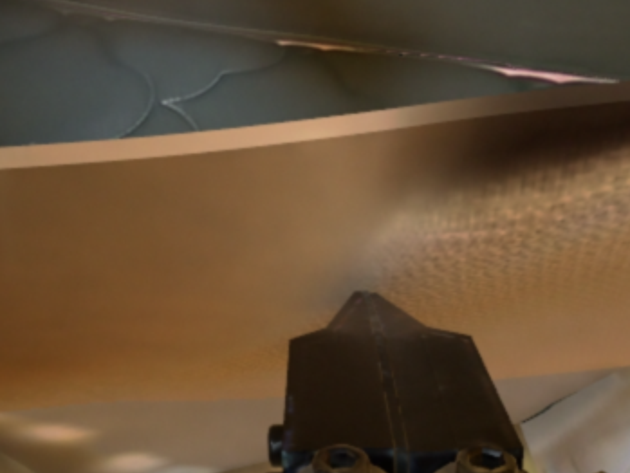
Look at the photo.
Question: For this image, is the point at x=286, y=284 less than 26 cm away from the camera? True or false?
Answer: true

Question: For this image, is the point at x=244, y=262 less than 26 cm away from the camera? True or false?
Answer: true

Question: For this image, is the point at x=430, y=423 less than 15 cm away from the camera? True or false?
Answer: true

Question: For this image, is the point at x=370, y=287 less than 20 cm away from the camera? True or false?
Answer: true

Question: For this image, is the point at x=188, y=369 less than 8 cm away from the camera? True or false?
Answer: false

